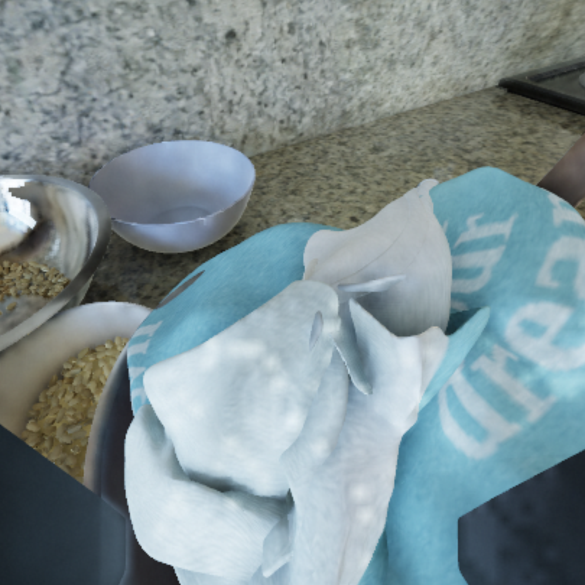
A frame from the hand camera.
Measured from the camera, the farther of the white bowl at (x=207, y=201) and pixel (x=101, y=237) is the white bowl at (x=207, y=201).
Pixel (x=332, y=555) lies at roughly nine centimetres from the camera.
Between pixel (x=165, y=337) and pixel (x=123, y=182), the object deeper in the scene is pixel (x=123, y=182).
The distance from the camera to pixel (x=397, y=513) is thirteen centimetres.
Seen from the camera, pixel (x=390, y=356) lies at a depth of eleven centimetres.
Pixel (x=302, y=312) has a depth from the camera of eleven centimetres.
